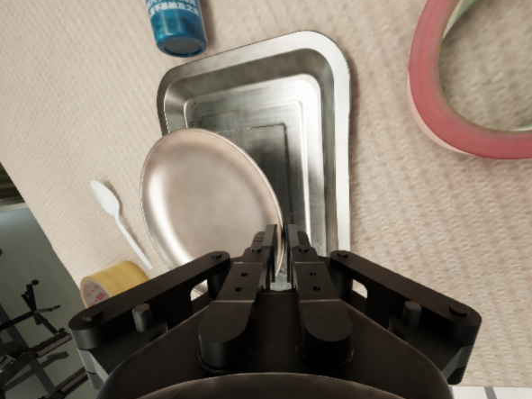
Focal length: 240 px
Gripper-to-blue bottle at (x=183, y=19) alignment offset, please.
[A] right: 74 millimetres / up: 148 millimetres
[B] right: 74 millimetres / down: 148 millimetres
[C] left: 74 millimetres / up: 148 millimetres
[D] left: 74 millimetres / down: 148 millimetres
C
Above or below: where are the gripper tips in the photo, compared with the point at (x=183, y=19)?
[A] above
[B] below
B
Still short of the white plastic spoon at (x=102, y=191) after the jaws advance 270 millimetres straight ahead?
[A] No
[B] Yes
A
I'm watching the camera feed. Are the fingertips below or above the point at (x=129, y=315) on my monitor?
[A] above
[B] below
A
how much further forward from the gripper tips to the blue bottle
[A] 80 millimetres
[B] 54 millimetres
A
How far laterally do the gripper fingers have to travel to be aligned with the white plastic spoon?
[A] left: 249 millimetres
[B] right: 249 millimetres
A
